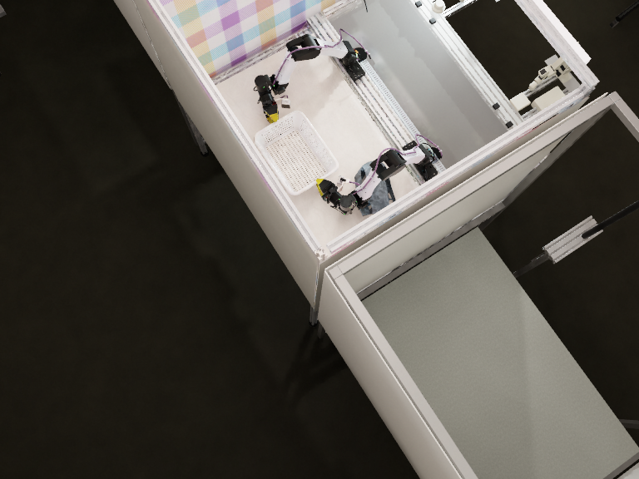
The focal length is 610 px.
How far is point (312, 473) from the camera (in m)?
3.240
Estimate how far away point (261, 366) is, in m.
3.374
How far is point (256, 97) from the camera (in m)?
2.950
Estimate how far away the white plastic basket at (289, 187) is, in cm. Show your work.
Physical size: about 26.9 cm
Edge pixels: (271, 168), (320, 136)
Apparent size = sqrt((320 - 271)^2 + (168 - 136)^2) = 59 px
Depth = focal length * physical size / apparent size = 610 * 26.9 / 59 = 278.1 cm
